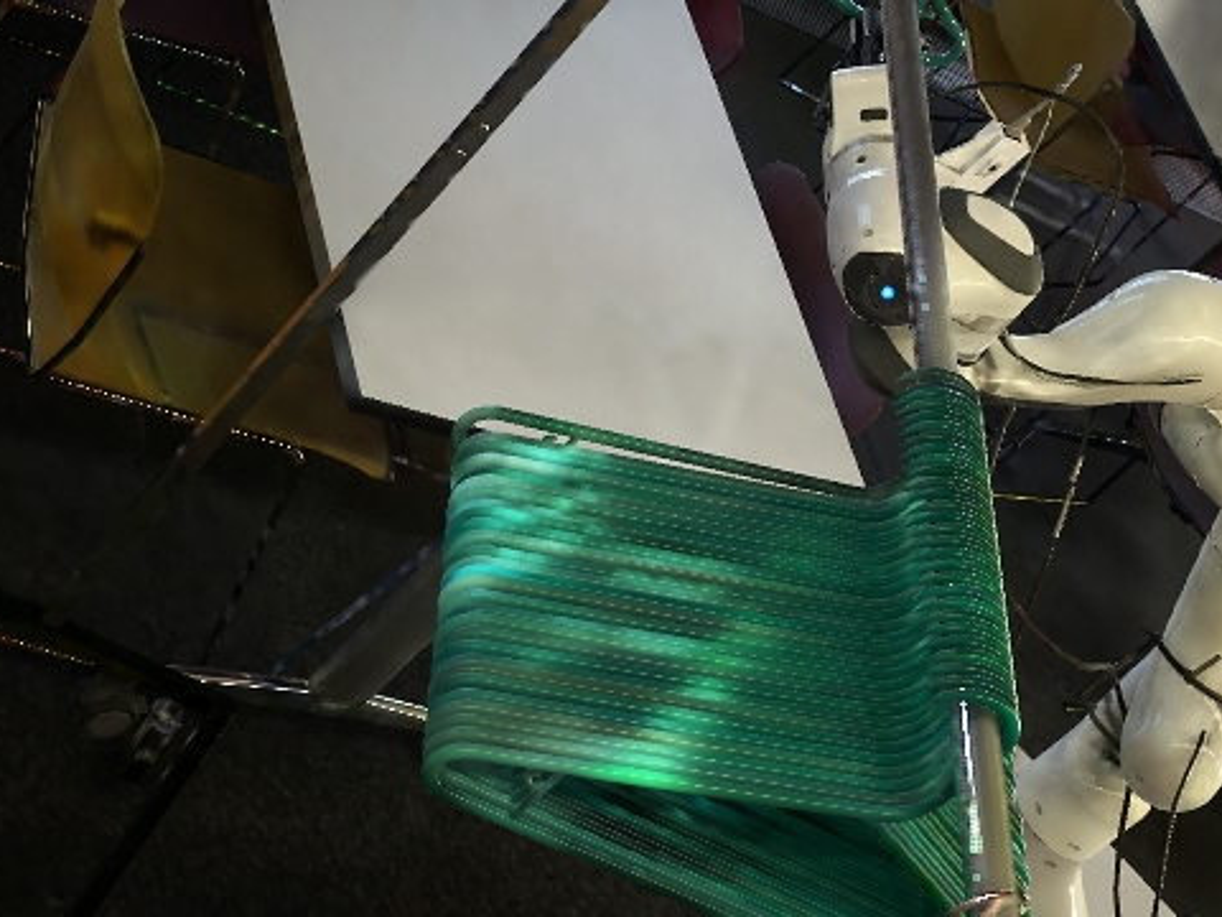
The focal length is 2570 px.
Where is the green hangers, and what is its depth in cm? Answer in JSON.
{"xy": [617, 696], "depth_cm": 137.5}
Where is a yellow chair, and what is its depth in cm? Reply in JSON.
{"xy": [182, 322], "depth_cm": 298.4}
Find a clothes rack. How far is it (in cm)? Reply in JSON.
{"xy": [490, 115], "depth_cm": 246.8}
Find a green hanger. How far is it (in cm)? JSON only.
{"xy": [851, 492], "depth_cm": 154.9}
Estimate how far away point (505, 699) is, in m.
1.350
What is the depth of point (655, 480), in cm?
151.1
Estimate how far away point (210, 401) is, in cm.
289.6
